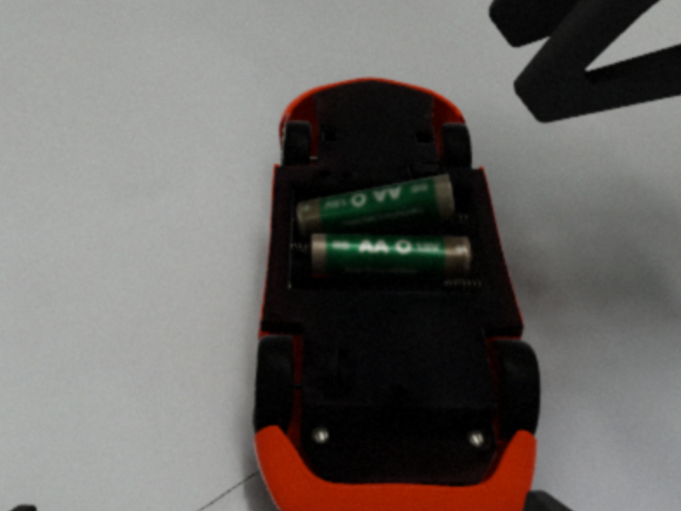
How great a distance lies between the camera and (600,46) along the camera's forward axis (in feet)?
0.549

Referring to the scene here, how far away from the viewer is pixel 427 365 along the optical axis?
178 millimetres

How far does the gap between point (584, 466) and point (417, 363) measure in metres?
0.065

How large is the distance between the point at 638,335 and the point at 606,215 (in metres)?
0.060

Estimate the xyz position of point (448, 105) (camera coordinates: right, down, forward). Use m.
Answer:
(0.040, -0.055, 0.269)

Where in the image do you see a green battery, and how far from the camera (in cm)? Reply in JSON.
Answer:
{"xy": [340, 258], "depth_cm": 21.0}

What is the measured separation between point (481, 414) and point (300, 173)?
0.333 feet

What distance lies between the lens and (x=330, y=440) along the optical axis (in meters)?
0.167

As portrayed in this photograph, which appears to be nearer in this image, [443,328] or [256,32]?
[443,328]

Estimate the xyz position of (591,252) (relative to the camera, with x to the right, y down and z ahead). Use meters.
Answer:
(0.093, 0.000, 0.264)

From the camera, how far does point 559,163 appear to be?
30.0 centimetres

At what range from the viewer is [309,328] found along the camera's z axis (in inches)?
7.27

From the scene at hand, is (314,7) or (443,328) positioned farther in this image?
(314,7)

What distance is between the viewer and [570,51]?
0.554 ft

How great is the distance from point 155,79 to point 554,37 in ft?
0.708

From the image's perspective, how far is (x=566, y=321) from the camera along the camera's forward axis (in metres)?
0.239

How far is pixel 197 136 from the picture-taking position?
0.303 metres
